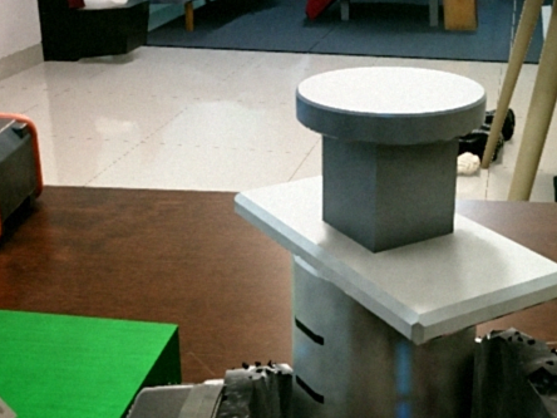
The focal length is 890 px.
point <551, 23> vs the syringe at <366, 237> nearer: The syringe at <366, 237>.
point <409, 161> distance from viewpoint: 8.6 cm.
estimated 3D distance, point <409, 161> to the syringe at <366, 237>: 0.9 cm.
point <462, 385> depth estimate: 9.4 cm.
